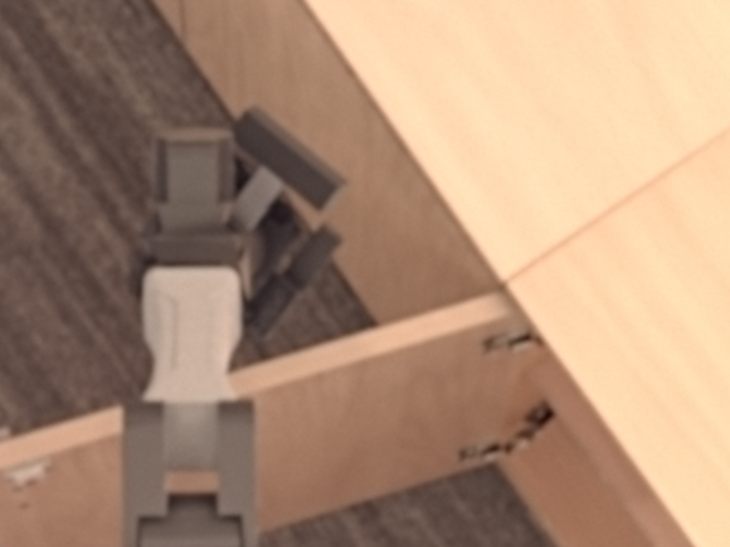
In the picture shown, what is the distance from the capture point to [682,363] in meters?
3.922

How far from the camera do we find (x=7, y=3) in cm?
486.7

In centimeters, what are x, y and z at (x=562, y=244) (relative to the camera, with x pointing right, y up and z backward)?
(14.7, 2.2, -393.6)

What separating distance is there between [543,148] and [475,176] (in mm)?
56

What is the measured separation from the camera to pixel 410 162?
3.969 metres

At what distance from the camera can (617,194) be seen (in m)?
3.942

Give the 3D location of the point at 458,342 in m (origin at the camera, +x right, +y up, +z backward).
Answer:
(0.071, -0.052, -4.003)

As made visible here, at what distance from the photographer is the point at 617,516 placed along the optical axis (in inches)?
185.84

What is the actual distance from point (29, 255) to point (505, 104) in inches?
38.26

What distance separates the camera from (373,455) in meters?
4.472

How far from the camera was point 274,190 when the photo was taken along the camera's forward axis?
12.599 ft

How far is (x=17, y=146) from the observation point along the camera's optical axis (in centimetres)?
484.4

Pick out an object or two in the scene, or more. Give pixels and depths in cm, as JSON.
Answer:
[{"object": "cabinet door", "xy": [359, 405], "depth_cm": 416.7}]
